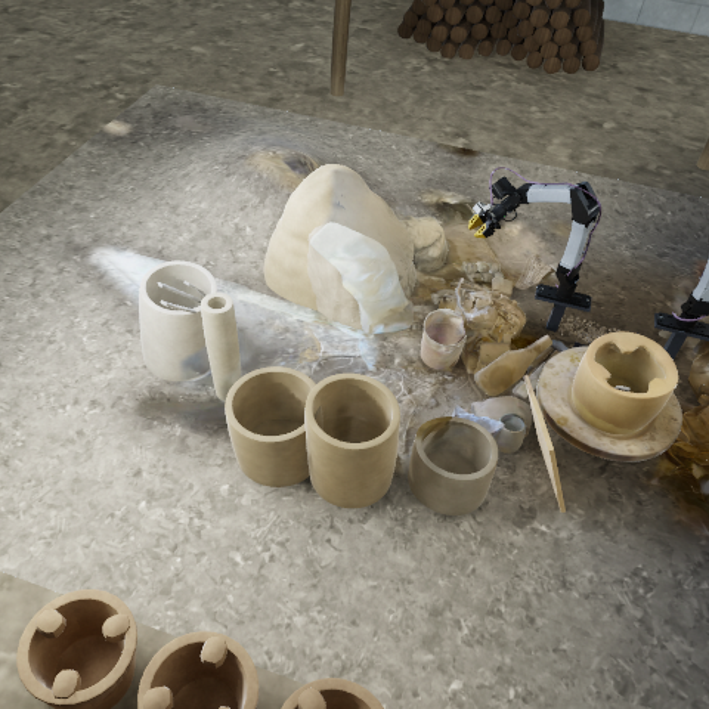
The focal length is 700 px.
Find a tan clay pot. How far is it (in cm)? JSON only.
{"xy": [640, 372], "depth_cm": 228.7}
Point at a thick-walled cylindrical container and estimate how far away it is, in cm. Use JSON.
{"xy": [460, 467], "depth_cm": 229.4}
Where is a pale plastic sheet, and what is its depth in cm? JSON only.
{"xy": [340, 242], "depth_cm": 257.4}
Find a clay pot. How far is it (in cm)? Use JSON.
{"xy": [353, 403], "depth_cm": 217.0}
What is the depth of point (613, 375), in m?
2.34
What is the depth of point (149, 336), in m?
2.40
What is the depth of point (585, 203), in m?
2.41
